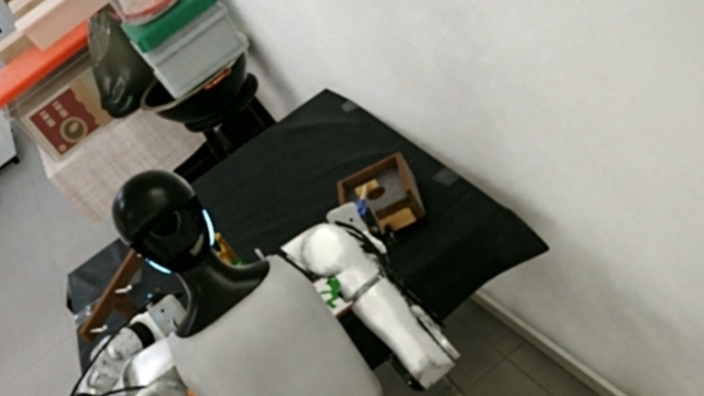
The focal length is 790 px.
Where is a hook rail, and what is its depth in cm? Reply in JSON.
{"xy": [128, 268], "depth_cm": 151.9}
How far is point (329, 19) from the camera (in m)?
1.776
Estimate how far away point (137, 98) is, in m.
2.928
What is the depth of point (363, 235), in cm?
108.2
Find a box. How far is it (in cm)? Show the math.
Position in the image: (185, 68)
Endpoints: (154, 70), (228, 16)
Span in pixels = √((228 − 154)² + (70 − 16)²) = 92 px
Actual span ≈ 29.1 cm
Depth = focal length × actual span ÷ span in pixels = 790 × 29.1 ÷ 92 = 249.9 cm
